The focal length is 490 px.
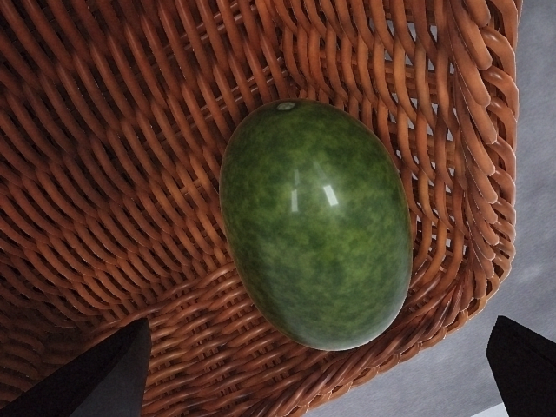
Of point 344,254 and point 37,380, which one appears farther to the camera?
point 37,380

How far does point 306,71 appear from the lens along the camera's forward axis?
0.144m

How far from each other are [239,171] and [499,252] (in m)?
0.095

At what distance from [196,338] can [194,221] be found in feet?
0.153

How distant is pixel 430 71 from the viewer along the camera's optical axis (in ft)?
0.393

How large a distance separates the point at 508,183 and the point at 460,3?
2.22 inches

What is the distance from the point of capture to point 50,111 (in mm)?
135

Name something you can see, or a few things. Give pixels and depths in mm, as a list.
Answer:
- green fruit (335, 194): 120 mm

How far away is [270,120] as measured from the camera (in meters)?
0.127

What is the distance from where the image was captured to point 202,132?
0.153 m

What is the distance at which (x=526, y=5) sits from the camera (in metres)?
0.177

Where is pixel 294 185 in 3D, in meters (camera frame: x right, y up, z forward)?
(0.004, 0.006, 0.121)

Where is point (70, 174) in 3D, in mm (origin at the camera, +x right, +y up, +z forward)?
(-65, 11, 153)

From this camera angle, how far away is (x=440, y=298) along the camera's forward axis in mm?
178

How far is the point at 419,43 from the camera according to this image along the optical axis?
11.5 cm

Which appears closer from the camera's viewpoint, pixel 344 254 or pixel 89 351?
pixel 89 351

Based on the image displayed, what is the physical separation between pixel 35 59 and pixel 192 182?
6.1cm

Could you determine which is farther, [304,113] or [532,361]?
[304,113]
